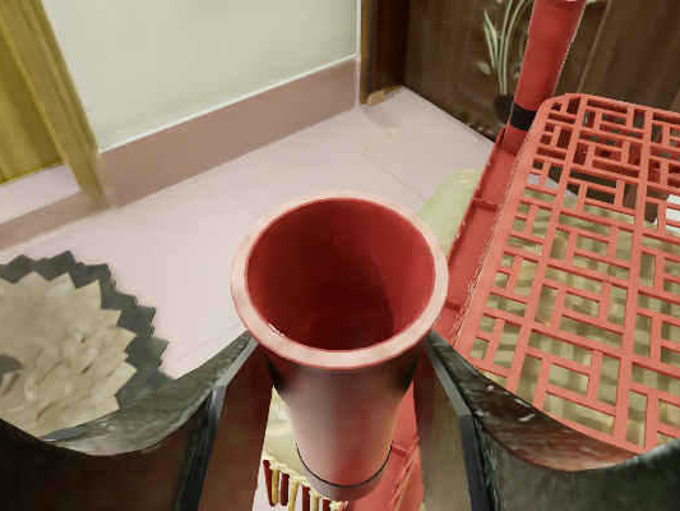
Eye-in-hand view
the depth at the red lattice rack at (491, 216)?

That's 48.9 centimeters.

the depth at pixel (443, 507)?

That's 10.2 centimeters.

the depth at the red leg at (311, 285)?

That's 14.9 centimeters.

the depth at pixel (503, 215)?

That's 37.8 centimeters.

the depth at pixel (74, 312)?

That's 107.9 centimeters.

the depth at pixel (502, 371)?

That's 29.0 centimeters.

